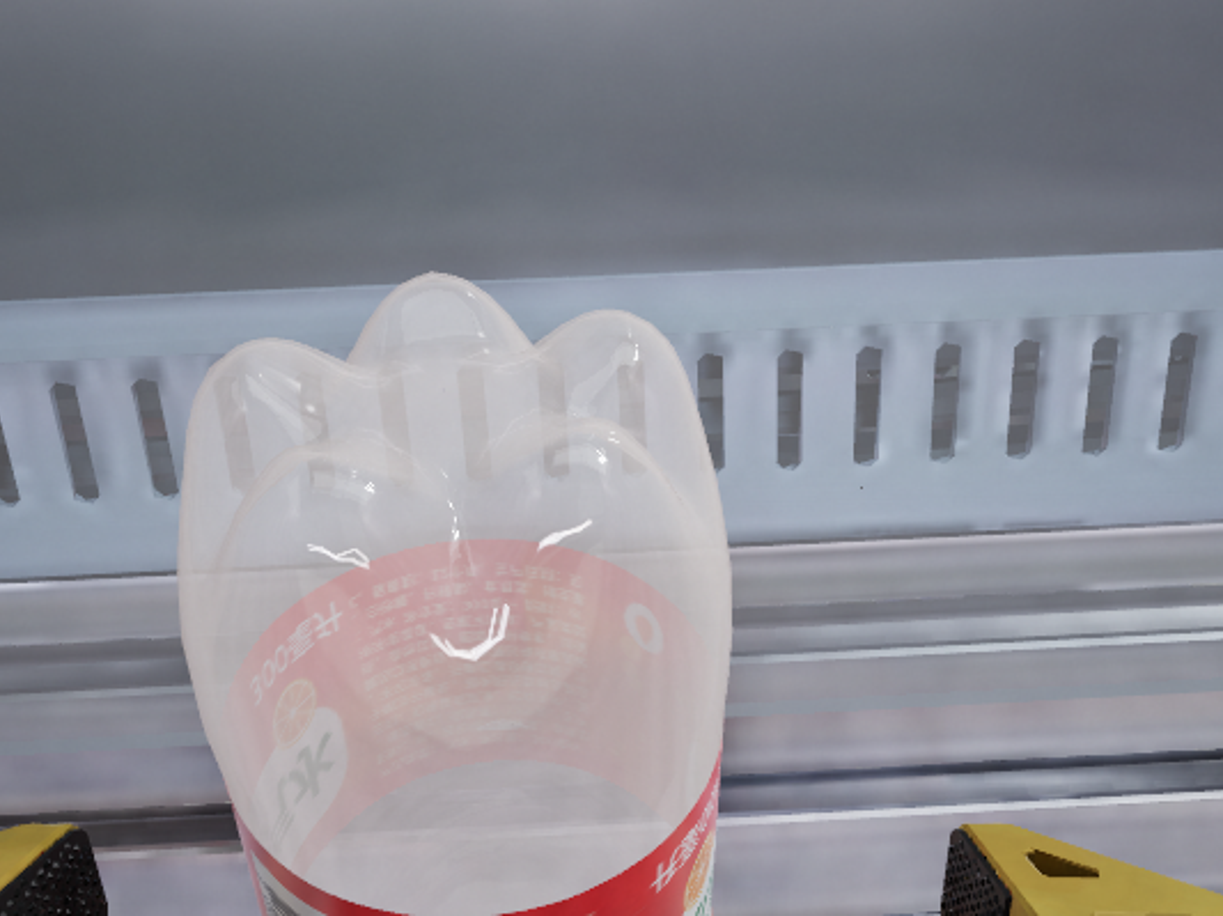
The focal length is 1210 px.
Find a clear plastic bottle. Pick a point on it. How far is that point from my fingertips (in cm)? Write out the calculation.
Where the fingertips would meet: at (527, 858), depth: about 12.6 cm
Clear plastic bottle: at (499, 710), depth: about 10.4 cm
Ahead = object depth - fingertip depth = 10.4 - 12.6 = -2.2 cm
Right of the fingertips: about -0.1 cm
Down from the fingertips: about -2.0 cm
Total distance = sqrt(ahead^2 + right^2 + down^2) = sqrt((-2.2)^2 + (-0.1)^2 + (-2.0)^2) = 3.0 cm
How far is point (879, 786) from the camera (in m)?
0.203
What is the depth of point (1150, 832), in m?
0.199
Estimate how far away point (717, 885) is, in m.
0.199
